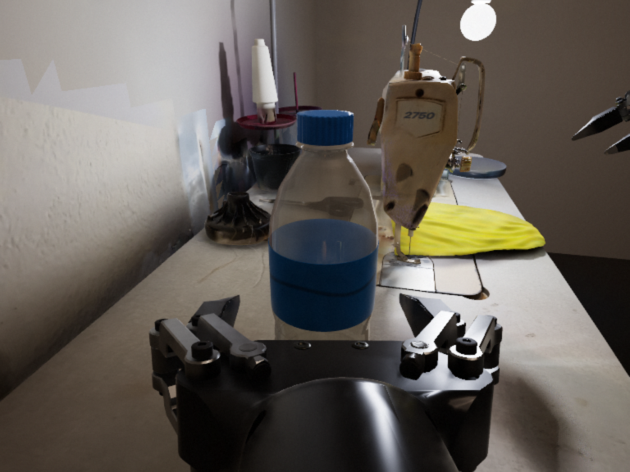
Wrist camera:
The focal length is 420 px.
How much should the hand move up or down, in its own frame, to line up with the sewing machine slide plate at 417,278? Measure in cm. 6.1 cm down
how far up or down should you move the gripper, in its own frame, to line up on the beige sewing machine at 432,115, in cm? 12.9 cm up
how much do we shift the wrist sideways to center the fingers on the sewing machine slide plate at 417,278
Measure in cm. 13.2 cm right
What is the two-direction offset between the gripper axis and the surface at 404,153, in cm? 10.7 cm right and 8.9 cm up
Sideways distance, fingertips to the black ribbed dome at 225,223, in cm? 12.0 cm left
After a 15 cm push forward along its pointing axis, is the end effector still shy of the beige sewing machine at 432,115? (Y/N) Y
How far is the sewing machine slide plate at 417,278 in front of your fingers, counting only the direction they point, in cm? 26.7 cm
